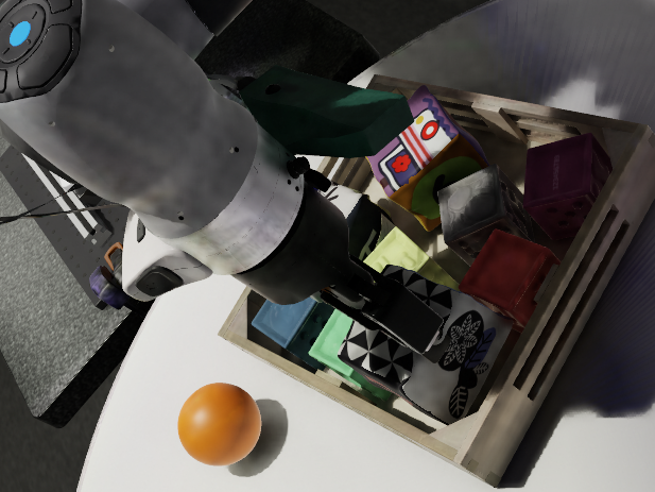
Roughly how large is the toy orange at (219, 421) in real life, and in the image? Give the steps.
Real size: about 7.1 cm
Endpoints: (219, 382), (219, 466)
Apparent size = 466 - 382 = 84 px
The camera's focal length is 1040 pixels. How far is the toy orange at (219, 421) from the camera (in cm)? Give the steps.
Depth = focal length * real size / apparent size = 1040 * 7.1 / 84 = 87.9 cm
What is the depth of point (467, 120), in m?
0.930
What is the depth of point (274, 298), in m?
0.650
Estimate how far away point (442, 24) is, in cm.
103.3
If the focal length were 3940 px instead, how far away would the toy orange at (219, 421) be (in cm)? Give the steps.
Depth = focal length * real size / apparent size = 3940 * 7.1 / 84 = 333.0 cm
